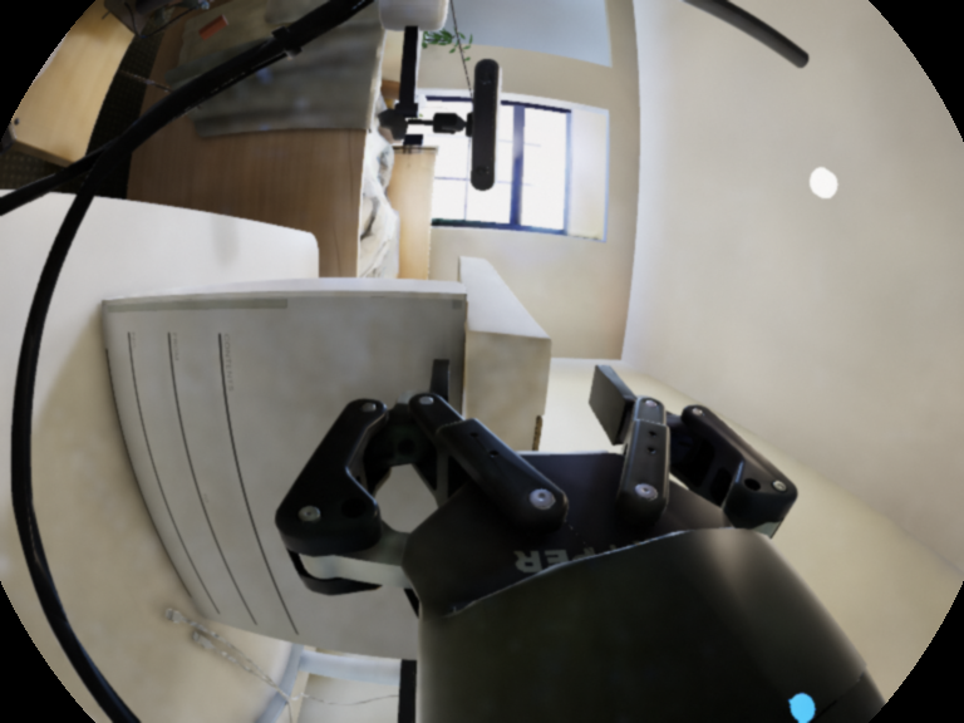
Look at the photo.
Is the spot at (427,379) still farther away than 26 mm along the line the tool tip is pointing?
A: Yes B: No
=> B
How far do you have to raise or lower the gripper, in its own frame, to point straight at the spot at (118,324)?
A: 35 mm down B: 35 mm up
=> B
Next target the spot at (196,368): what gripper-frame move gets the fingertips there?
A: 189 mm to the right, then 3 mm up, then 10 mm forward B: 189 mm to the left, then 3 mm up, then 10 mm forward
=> B
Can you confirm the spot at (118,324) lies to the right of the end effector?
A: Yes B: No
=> B
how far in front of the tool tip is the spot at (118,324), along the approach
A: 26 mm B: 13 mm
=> B
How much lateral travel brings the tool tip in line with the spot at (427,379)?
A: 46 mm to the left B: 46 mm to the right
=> A
